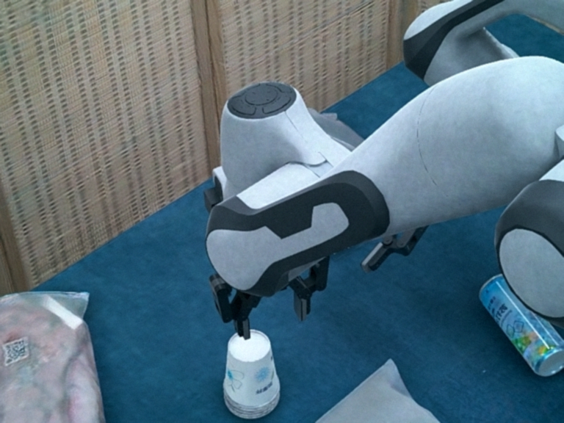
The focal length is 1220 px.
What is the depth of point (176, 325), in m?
1.677
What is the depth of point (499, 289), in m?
1.643
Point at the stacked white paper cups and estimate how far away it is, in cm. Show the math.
Position in the image: (249, 375)
Opposite edges: (225, 375), (274, 364)
Span in the image = sqrt((274 - 225)^2 + (375 - 364)^2) = 50 px
Actual span: about 6.4 cm
Distance = focal length * actual span / span in the image = 1220 * 6.4 / 50 = 156.2 cm
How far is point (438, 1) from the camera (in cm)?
252.6
